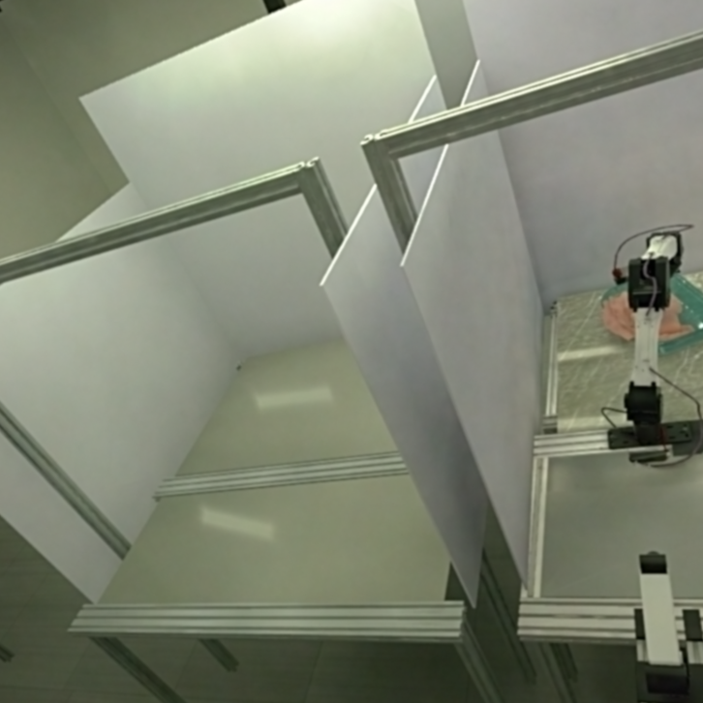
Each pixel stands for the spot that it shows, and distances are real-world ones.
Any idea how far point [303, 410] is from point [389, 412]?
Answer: 117 centimeters
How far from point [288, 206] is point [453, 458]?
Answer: 125 centimeters
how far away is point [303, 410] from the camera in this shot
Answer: 234 centimeters
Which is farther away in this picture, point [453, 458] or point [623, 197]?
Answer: point [623, 197]
